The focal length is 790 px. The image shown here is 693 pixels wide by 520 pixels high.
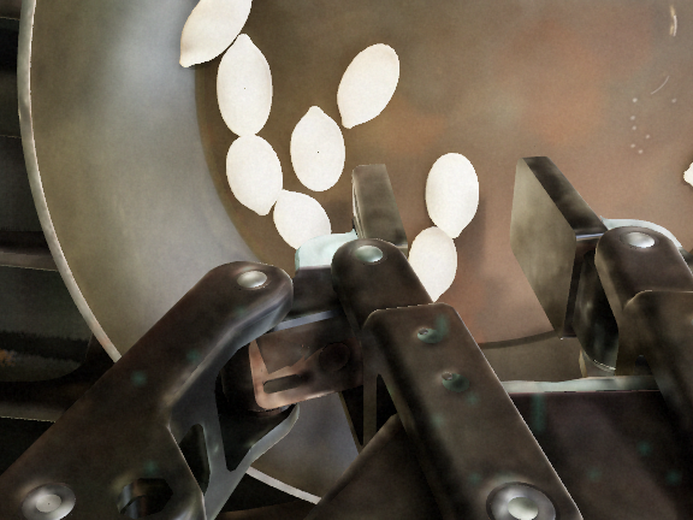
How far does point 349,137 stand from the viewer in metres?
0.190

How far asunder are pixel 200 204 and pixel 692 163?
0.121 meters

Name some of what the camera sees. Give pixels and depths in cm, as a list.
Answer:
- pumpkin seed [449,194]: 19.6 cm

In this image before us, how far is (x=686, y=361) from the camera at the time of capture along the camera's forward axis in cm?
9.3

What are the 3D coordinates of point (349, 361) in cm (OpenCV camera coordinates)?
(0.0, 1.6, 12.6)

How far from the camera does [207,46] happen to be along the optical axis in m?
0.173

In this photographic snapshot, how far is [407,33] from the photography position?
18.0 cm

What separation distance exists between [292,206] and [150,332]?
0.303 ft

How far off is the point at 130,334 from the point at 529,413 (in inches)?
4.13

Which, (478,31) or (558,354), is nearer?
(478,31)

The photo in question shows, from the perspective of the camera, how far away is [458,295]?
0.701 ft

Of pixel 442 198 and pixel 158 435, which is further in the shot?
pixel 442 198

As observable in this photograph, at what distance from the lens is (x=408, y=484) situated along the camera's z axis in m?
0.085

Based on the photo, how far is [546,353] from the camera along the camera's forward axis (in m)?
0.221

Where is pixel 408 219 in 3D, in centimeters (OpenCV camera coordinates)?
(1.6, -1.0, 20.2)

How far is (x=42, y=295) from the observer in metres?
0.269

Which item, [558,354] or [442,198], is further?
[558,354]

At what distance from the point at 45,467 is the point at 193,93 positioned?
115 mm
